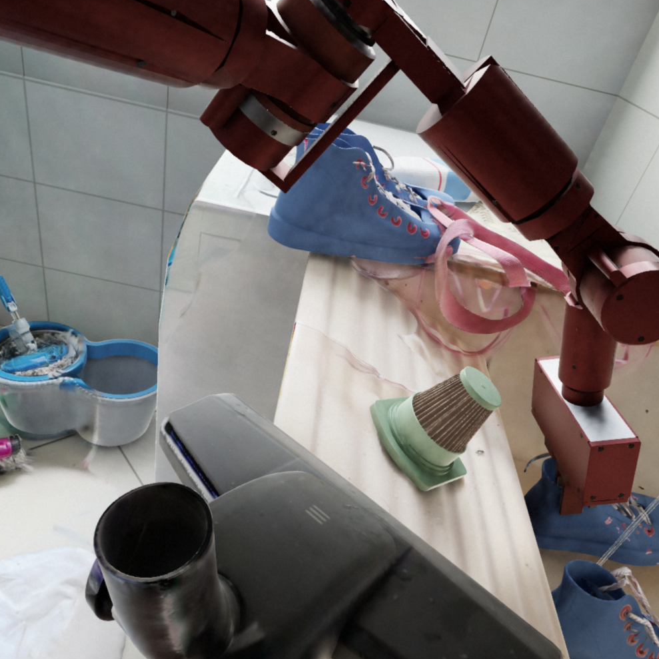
So how far away from us is the cream tote bag located at [480, 238] in this picture (m)? Format: JSON
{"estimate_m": 0.670}
For the green vacuum filter located at [446, 416] and the blue spin mop located at [16, 366], which is farther from the camera? Format: JSON
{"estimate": "blue spin mop"}
Find the distance between pixel [403, 634] and the camera. (Unit: m) Format: JSON
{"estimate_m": 0.254}
Which is farther away in this picture, pixel [164, 158] or pixel [651, 546]? Format: JSON
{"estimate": "pixel [164, 158]"}
